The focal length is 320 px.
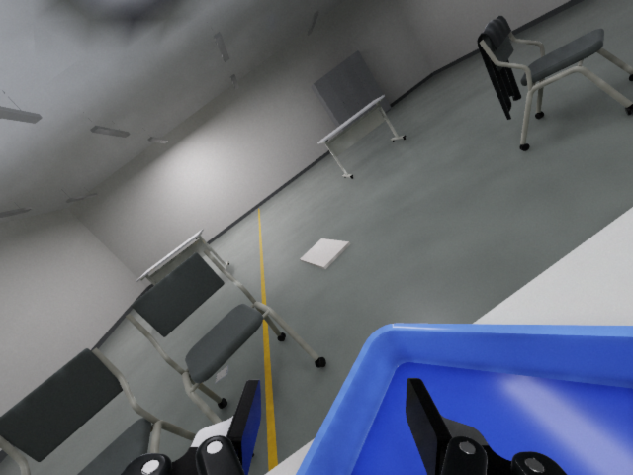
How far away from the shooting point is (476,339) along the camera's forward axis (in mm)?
328

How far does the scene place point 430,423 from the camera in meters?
0.119

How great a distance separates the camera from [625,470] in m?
0.216

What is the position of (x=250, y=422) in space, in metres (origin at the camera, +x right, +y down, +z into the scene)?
(-0.027, 0.075, 0.128)

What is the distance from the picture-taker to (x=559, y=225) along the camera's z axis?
5.025ft

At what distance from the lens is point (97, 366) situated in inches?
58.54

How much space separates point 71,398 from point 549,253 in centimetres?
227.7

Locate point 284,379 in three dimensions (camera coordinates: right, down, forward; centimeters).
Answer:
(-19.0, 83.9, 186.8)

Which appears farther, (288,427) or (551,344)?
(288,427)

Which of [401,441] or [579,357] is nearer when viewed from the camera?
[579,357]

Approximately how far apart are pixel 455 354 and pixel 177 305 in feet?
6.028

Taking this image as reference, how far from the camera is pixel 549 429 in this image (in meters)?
0.260

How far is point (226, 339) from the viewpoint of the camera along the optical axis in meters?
1.636

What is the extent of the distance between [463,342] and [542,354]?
0.071 meters

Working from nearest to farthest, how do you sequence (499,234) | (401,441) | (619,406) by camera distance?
(619,406)
(401,441)
(499,234)

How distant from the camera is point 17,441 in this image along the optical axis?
4.538 ft

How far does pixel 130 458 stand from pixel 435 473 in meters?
1.592

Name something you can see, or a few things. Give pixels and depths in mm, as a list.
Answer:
- chair (238, 332): 1618 mm
